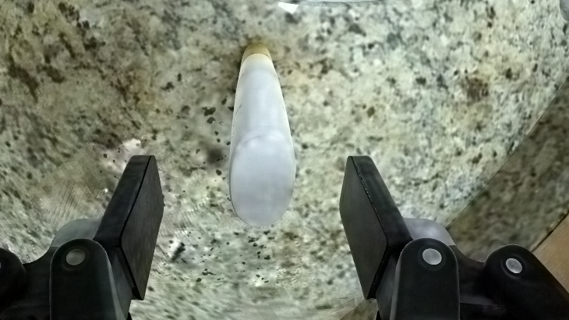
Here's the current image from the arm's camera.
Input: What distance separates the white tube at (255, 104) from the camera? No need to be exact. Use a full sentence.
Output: Seen from the camera, the white tube at (255, 104) lies at a depth of 12 centimetres.
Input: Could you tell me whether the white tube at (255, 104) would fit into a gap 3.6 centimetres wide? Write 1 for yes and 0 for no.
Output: 1
